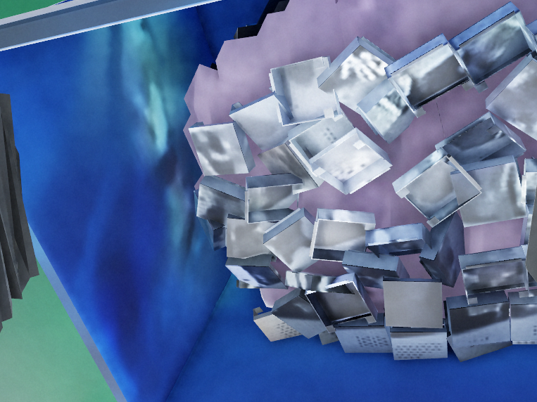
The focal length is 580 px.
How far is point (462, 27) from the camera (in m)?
0.387
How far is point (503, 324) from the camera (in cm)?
43.2
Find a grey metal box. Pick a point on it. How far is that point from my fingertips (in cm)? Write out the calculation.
Where the fingertips would meet: pixel (278, 186), depth ≈ 8.2 cm
Grey metal box: pixel (219, 140), depth ≈ 44.9 cm
Ahead = object depth - fingertip depth = 44.9 - 8.2 = 36.7 cm
Right of the fingertips ≈ -3.8 cm
Down from the fingertips ≈ -1.0 cm
Distance = √(ahead² + right² + down²) = √(36.7² + (-3.8)² + (-1.0)²) = 36.9 cm
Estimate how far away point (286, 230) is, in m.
0.457
